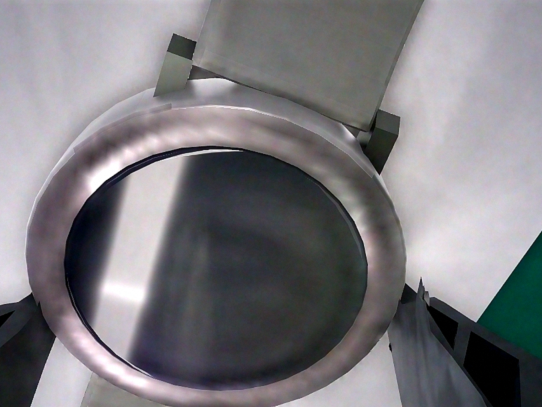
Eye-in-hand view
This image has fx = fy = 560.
**What's the z-distance of the grey watch at pixel (266, 250) from the camera?
1) 3cm
2) 7cm**
2) 7cm

**Estimate the distance from the camera to point (13, 238).
1) 4cm
2) 8cm**
2) 8cm

**distance camera point (215, 400)
1) 8cm
2) 32cm
3) 16cm**
1) 8cm

